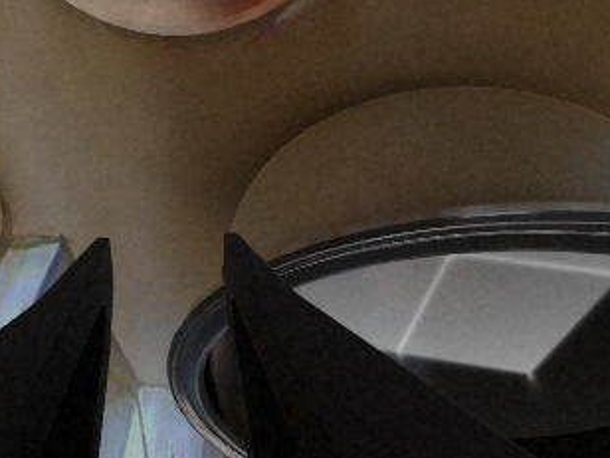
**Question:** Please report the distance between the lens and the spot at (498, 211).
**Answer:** 14.6 centimeters

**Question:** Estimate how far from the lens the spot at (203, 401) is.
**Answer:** 24.3 centimeters

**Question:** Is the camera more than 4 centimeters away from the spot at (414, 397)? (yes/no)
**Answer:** Yes

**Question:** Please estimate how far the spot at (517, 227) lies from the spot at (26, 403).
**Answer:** 12.8 centimeters

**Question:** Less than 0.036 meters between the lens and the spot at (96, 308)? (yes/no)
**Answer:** No

